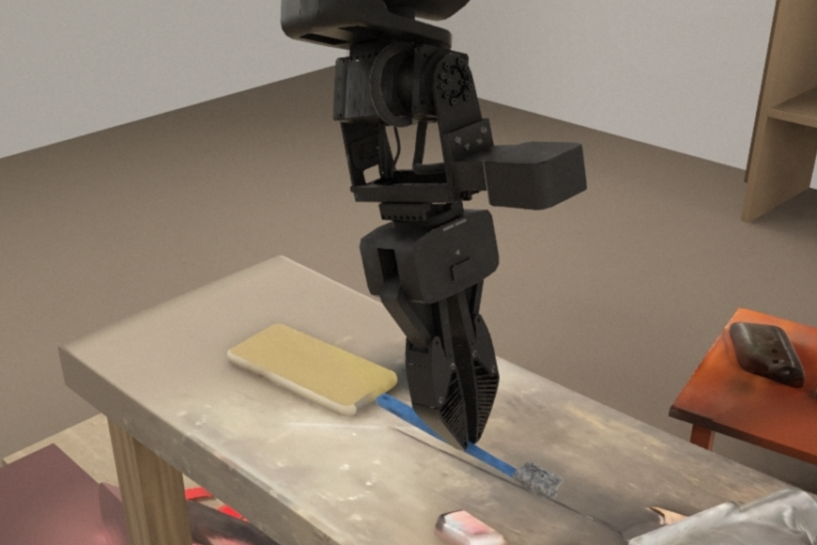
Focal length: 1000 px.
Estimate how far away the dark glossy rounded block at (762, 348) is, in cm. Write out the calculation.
Actual span ≈ 13.3 cm
Edges: (730, 338), (801, 362)
Apparent span = √((801 − 730)² + (362 − 338)²) = 75 px
Depth = focal length × actual span ÷ apparent span = 1000 × 13.3 ÷ 75 = 177.3 cm
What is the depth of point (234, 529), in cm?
120.3
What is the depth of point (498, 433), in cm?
80.9
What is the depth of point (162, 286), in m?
2.505
